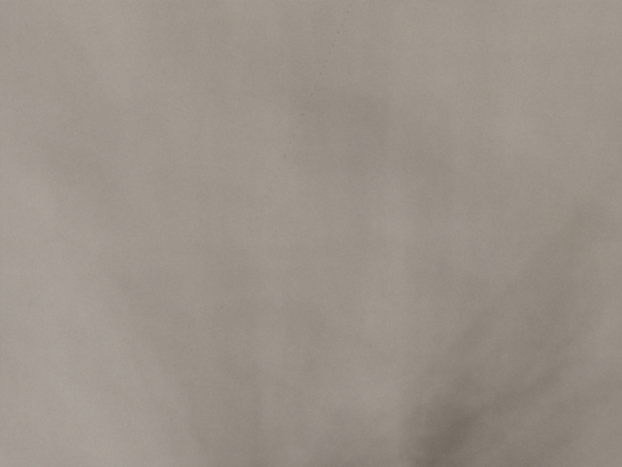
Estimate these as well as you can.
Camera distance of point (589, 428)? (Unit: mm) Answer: 101
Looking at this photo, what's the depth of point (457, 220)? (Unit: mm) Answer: 91
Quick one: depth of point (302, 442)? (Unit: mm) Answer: 102
